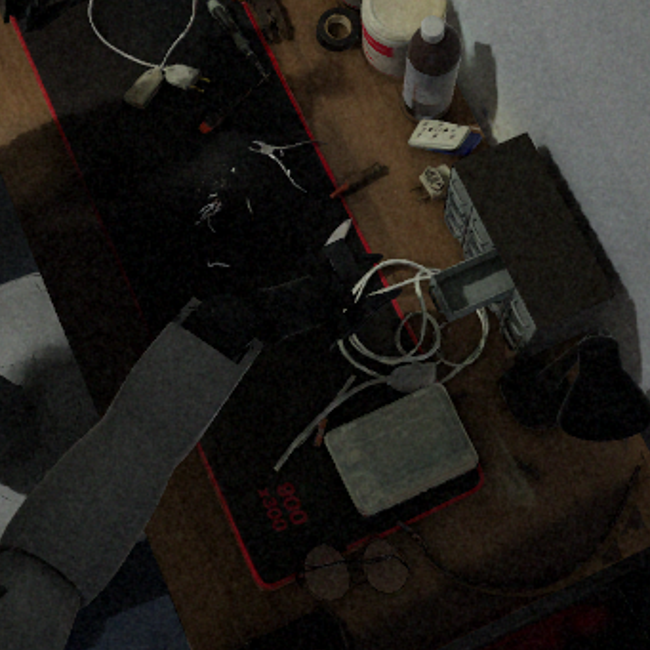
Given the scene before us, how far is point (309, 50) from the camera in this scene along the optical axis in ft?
4.768

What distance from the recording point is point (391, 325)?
1345mm

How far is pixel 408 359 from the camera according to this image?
1.314 m

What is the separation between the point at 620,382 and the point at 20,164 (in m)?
0.852

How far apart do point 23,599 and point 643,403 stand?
1.915 ft

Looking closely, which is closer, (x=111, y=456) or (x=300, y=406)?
(x=111, y=456)

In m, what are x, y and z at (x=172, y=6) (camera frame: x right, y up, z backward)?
(-0.210, 0.441, -1.477)

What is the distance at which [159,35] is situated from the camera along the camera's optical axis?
1.467 metres

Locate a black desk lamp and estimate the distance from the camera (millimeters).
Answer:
(593, 389), 996 millimeters

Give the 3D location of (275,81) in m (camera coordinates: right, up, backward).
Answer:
(-0.067, 0.331, -1.441)

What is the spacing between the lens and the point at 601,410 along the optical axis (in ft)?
3.257

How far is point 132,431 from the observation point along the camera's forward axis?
3.304 ft

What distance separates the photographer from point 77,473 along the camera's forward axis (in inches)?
38.15

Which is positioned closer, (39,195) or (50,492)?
(50,492)

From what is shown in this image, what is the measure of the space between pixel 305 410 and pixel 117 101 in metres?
0.496

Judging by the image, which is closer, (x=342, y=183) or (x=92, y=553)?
(x=92, y=553)

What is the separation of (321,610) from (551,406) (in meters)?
0.369

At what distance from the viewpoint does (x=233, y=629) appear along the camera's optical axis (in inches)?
49.63
